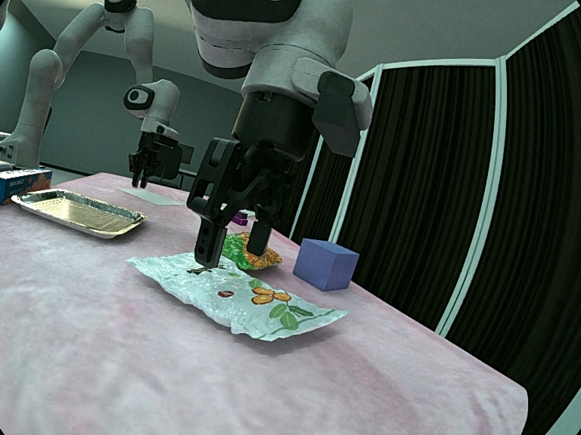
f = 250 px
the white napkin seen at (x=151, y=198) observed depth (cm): 71.5
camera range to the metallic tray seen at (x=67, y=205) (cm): 35.9
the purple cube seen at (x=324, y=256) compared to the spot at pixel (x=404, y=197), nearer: purple cube seen at (x=324, y=256)
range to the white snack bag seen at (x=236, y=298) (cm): 21.9
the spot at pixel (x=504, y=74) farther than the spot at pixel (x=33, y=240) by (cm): 30.9
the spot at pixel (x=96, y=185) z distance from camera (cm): 63.8
